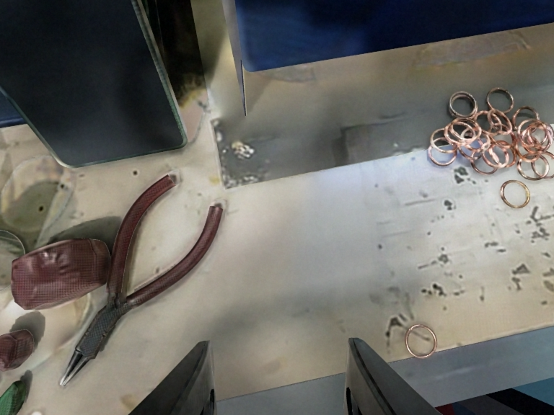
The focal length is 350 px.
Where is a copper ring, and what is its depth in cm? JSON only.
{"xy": [408, 331], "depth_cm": 21.8}
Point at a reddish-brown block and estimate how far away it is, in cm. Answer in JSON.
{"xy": [59, 284], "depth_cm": 19.8}
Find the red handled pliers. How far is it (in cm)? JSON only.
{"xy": [137, 298], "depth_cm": 21.0}
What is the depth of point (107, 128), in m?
0.21
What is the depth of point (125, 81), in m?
0.19
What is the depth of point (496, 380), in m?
0.22
